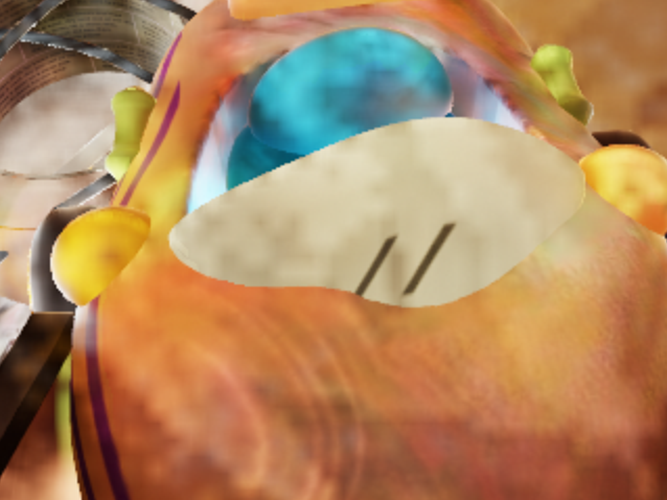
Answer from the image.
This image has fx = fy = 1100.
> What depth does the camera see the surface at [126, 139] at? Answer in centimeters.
Roughly 14.6 cm from the viewpoint.
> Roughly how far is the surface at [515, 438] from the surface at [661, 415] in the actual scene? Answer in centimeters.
approx 1.7 cm
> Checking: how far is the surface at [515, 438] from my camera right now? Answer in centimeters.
The camera is 10.5 cm from the surface at [515, 438].
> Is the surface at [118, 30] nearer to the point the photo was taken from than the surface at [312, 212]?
No
